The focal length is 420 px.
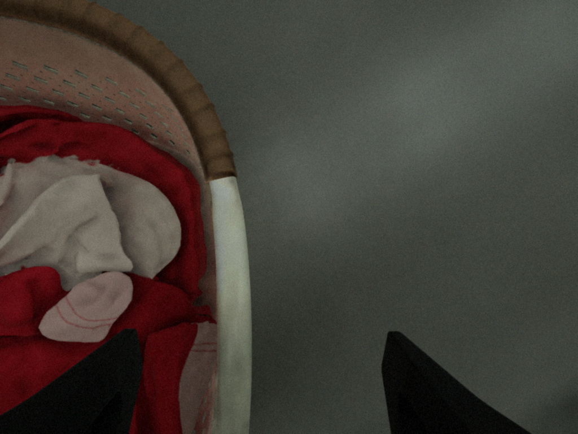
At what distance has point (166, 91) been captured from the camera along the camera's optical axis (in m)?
0.132

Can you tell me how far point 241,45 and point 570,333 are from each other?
1.004 ft

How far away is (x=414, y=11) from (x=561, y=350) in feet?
0.853

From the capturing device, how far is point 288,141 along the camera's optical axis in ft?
0.940

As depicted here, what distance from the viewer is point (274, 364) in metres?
0.289

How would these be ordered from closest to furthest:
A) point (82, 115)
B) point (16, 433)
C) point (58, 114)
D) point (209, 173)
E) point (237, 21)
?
1. point (16, 433)
2. point (209, 173)
3. point (58, 114)
4. point (82, 115)
5. point (237, 21)

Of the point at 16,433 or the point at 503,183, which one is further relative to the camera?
the point at 503,183

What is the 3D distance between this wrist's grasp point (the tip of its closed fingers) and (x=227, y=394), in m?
0.017

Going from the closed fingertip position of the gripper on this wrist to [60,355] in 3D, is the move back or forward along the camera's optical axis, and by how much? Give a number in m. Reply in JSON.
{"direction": "forward", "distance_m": 0.091}

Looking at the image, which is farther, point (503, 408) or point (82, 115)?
point (503, 408)

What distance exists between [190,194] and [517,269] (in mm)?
231

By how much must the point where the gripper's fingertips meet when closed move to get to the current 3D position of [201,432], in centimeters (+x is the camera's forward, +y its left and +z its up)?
(11.0, 3.9, -7.8)

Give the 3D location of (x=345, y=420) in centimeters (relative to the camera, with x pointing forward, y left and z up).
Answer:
(29.2, -3.9, -14.1)

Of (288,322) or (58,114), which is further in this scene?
(288,322)

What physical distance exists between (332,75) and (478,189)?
0.129 meters

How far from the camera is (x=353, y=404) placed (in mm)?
292

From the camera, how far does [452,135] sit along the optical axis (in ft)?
0.961

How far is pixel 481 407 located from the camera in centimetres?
7.3

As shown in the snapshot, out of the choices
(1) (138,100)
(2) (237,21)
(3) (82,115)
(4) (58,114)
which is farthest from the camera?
(2) (237,21)

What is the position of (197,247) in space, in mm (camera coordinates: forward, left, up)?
(251, 55, -18)

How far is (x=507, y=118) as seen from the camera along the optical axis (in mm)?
295

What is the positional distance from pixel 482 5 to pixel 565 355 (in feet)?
0.830

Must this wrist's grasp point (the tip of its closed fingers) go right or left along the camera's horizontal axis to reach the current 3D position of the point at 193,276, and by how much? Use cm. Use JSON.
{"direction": "left", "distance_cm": 4.7}

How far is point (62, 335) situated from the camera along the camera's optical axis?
7.65 inches

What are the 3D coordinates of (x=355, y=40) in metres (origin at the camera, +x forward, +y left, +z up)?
(0.288, -0.045, 0.120)

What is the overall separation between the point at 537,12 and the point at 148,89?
28.0cm

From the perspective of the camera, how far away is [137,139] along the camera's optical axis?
0.236 m
